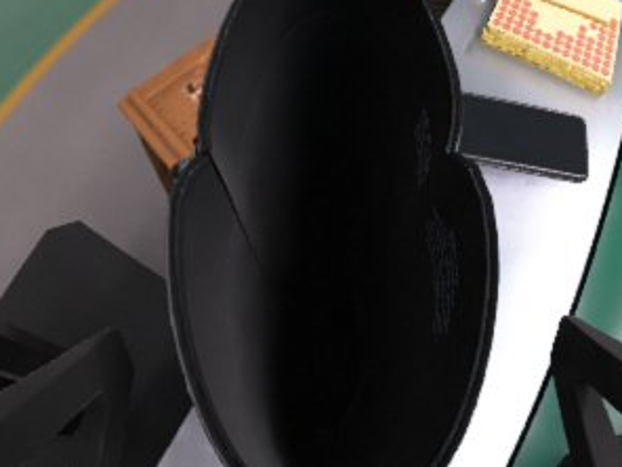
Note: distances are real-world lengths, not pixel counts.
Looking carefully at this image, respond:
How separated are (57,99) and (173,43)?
0.442 metres

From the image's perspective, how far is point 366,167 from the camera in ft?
0.642

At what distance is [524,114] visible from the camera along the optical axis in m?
0.469

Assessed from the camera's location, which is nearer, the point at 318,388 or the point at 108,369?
the point at 108,369

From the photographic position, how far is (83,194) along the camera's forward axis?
4.542 feet

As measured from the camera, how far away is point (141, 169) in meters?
1.401

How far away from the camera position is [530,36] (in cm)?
49.7

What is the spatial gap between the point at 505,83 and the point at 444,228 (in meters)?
0.457

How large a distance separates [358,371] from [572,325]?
277 mm

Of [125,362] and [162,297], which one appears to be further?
[162,297]

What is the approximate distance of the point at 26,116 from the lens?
1.534 m

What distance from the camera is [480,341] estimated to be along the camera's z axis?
79 mm

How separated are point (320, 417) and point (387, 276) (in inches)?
8.37

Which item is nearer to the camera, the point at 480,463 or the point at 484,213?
the point at 484,213

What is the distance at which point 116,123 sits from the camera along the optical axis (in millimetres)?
1480

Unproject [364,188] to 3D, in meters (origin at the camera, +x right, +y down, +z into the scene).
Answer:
(0.021, -0.018, 0.203)

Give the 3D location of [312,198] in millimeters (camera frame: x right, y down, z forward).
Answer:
(1, -18, 257)
